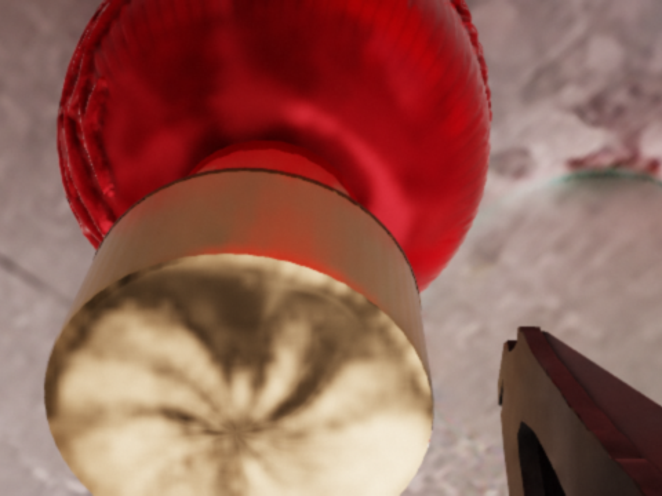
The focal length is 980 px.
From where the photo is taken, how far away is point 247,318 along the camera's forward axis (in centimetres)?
11.2

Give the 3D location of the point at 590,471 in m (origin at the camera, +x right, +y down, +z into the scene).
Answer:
(0.023, 0.020, 0.089)

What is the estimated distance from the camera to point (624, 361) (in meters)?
0.41

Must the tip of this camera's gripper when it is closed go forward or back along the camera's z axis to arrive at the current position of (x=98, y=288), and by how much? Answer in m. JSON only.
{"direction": "back", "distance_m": 0.017}

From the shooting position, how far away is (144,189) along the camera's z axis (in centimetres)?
16.3

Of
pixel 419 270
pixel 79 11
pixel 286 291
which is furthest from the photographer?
pixel 79 11

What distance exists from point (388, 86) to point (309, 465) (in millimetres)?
65

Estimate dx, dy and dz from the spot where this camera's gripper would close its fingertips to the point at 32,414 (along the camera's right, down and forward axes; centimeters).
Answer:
(-11.4, 5.7, 29.7)

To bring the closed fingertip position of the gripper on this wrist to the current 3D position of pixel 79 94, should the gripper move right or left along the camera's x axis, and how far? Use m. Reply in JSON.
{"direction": "left", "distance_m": 0.027}

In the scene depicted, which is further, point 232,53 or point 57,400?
point 232,53

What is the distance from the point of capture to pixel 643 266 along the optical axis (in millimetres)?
382

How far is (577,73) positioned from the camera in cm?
34.2

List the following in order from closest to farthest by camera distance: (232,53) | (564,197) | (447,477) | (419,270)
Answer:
(232,53) < (419,270) < (564,197) < (447,477)

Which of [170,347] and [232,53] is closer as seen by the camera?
[170,347]

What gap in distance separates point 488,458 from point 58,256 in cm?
20.5

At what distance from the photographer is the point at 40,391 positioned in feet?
1.38

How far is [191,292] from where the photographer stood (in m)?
0.11

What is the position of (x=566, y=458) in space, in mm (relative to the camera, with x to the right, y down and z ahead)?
(23, 21, 97)

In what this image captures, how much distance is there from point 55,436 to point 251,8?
0.07m

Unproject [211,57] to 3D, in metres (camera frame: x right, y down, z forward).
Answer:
(-0.019, -0.030, 0.155)

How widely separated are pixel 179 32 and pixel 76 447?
6.9 cm

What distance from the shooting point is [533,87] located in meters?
0.34

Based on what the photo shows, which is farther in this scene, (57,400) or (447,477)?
(447,477)

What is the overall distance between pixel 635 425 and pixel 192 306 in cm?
4.9

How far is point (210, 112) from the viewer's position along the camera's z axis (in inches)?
6.12

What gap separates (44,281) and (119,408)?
28.7 centimetres

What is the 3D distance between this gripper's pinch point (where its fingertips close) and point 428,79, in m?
0.06
